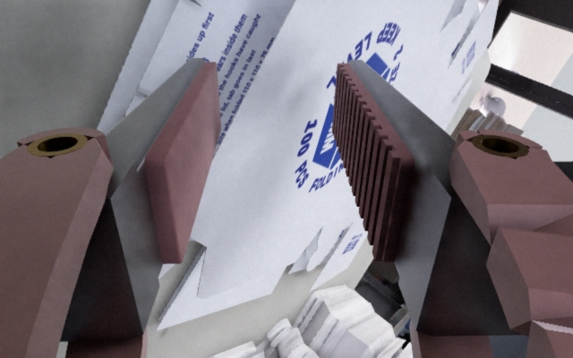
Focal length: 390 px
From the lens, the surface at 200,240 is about 4.6 inches away.
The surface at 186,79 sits 3.3 inches from the camera.
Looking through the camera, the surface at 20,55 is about 3.8 inches away.
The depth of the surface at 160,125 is 2.5 inches.
